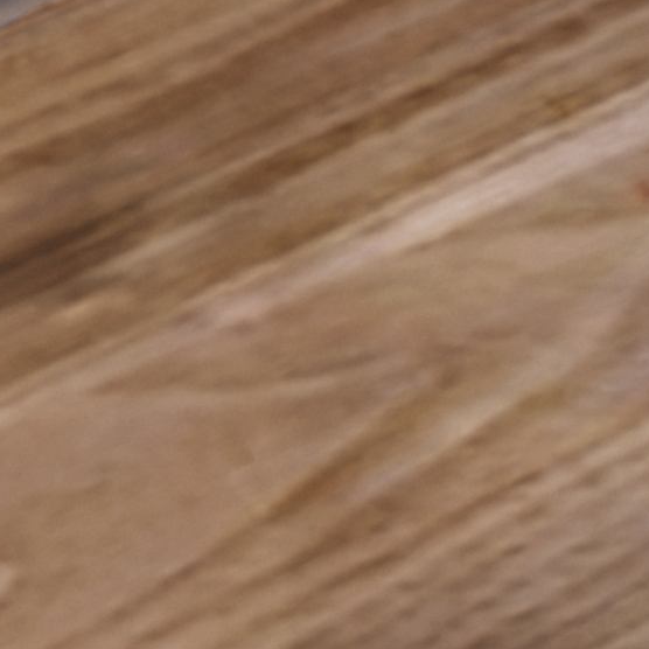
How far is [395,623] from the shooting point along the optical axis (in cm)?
18.7

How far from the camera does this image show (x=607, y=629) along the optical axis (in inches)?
7.40

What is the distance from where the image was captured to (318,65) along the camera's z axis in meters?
0.229

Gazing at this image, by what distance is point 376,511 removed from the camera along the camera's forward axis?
0.638 ft

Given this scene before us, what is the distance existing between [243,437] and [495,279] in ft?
0.161

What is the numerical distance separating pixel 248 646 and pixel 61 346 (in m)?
0.057

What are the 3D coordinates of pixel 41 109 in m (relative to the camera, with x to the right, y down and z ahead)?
(-0.048, -0.036, 0.223)

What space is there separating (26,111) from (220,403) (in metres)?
0.063

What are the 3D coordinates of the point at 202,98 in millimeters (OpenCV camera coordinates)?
(-21, -38, 225)

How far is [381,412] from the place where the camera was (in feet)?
0.661

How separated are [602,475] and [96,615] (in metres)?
0.080

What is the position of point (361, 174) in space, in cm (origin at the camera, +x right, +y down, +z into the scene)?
(0.6, -2.5, 22.0)

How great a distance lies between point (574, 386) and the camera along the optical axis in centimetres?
20.5

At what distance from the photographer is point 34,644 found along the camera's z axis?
18.3cm

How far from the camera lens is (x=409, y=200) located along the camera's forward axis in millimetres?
218

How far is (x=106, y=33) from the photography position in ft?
0.756
